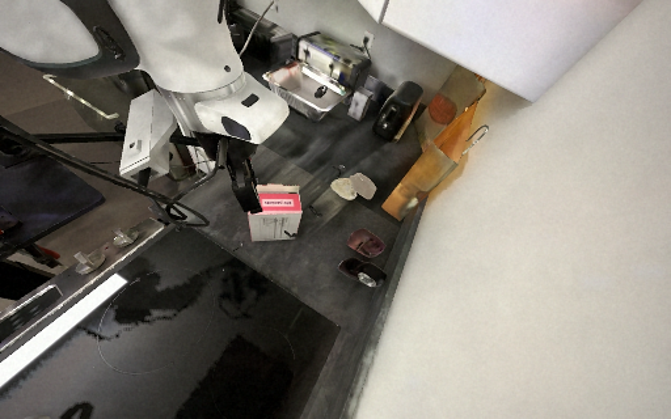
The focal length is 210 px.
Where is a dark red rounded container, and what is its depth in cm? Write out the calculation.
Position in the image: (363, 238)
Edges: (351, 233), (380, 252)
Size in the image = √((380 − 351)² + (252 − 233)²) = 35 px
Physical size ≈ 10.1 cm
Distance = focal length × physical size ÷ size in the image = 210 × 10.1 ÷ 35 = 60.6 cm
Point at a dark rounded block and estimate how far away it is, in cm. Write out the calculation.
Position in the image: (350, 267)
Edges: (340, 262), (385, 280)
Size in the image = √((385 − 340)² + (280 − 262)²) = 48 px
Physical size ≈ 12.7 cm
Distance = focal length × physical size ÷ size in the image = 210 × 12.7 ÷ 48 = 55.6 cm
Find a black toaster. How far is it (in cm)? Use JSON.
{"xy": [409, 100], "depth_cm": 91.6}
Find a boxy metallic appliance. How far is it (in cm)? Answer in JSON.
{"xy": [326, 60], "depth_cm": 99.9}
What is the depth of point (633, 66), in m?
0.25
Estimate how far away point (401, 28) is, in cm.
44.7
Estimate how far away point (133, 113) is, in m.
0.26
